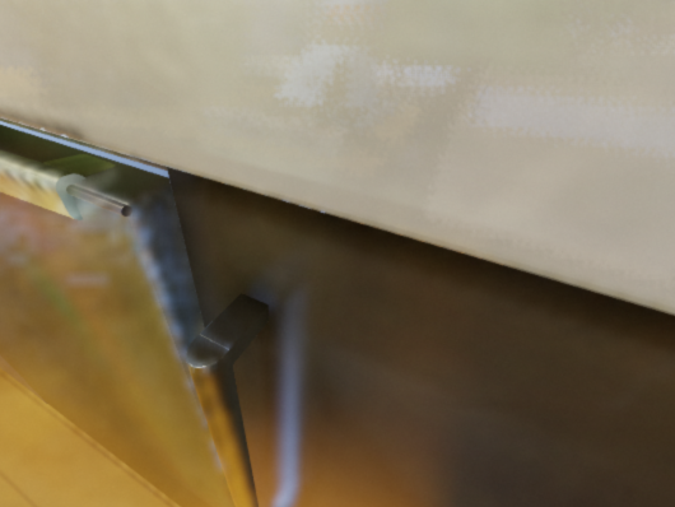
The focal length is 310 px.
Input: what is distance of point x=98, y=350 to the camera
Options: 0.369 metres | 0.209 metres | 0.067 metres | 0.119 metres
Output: 0.209 metres
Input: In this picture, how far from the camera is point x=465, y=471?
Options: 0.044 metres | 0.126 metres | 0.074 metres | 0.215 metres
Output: 0.126 metres
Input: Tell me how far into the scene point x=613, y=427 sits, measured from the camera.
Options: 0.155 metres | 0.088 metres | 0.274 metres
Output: 0.088 metres
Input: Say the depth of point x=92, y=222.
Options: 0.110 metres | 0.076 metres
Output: 0.110 metres
